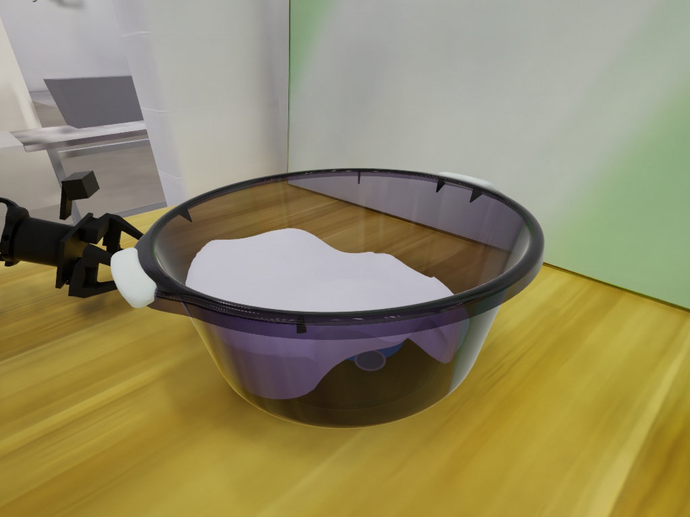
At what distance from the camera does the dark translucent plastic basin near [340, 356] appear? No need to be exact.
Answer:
26 centimeters
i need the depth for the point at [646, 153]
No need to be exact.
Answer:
48 centimeters
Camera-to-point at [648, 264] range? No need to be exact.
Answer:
50 centimeters
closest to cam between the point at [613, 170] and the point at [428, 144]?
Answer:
the point at [613, 170]
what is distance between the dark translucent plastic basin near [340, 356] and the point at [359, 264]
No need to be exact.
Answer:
23 centimeters
